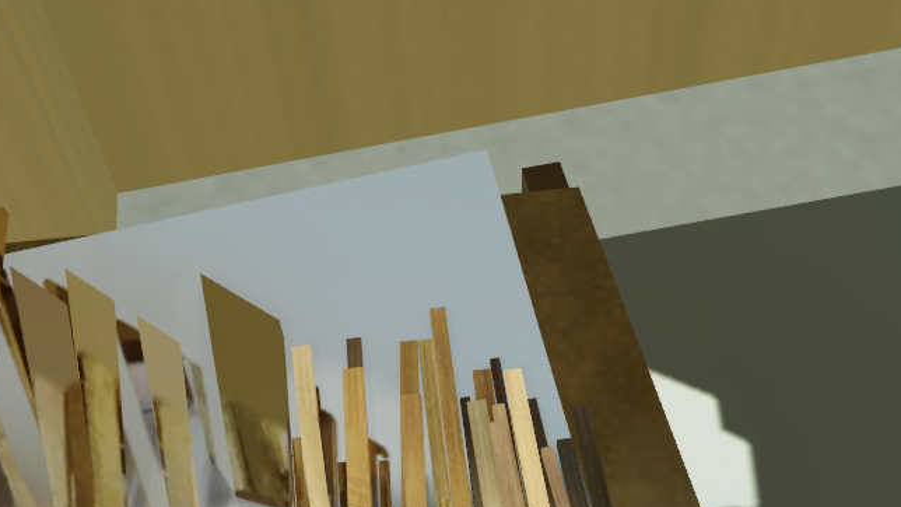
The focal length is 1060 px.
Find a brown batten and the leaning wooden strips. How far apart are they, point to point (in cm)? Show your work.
Brown batten: at (441, 481), depth ≈ 107.7 cm
Leaning wooden strips: at (93, 384), depth ≈ 112.1 cm
Difference in the image plane ≈ 37.6 cm
Depth difference = 112.1 - 107.7 = 4.4 cm
Total distance = √(difference in the image plane² + depth difference²) = √(37.6² + 4.4²) = 37.9 cm
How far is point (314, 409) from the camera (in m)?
1.152
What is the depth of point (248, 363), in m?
1.192
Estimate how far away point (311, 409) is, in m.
1.153
